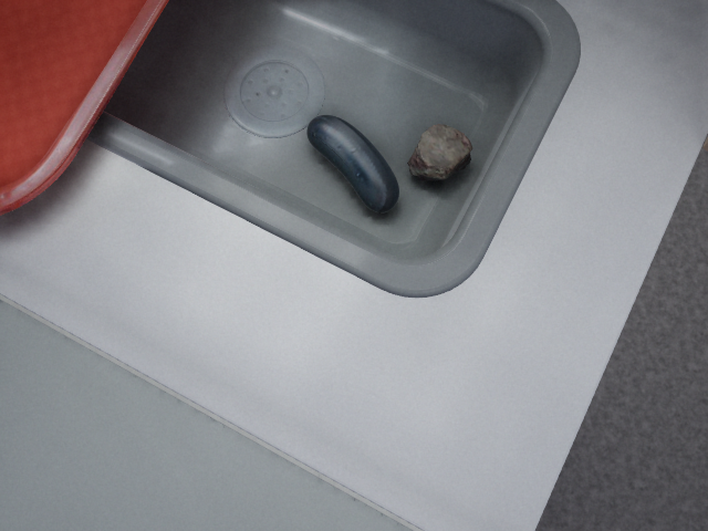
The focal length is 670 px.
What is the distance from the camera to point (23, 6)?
0.350m

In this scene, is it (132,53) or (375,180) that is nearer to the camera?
(132,53)

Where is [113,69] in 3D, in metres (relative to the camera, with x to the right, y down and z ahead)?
(-0.117, -0.095, 0.323)

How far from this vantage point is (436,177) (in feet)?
1.228

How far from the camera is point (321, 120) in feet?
1.244

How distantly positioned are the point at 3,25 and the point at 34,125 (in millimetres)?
61

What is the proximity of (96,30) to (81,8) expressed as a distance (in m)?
0.016

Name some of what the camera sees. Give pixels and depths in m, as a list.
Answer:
- brown grey rock (447,157): 0.371 m

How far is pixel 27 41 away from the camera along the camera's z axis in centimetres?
34.5

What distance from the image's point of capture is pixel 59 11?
34.9 cm

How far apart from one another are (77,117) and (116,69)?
0.100 feet

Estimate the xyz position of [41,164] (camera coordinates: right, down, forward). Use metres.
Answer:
(-0.150, -0.048, 0.319)

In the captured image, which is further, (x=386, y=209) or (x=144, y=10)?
(x=386, y=209)

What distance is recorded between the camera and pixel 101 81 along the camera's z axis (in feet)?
1.055

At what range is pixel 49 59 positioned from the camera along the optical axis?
1.121 ft

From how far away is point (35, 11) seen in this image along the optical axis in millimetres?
349

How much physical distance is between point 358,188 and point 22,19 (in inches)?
7.75

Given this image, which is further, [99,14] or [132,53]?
[99,14]
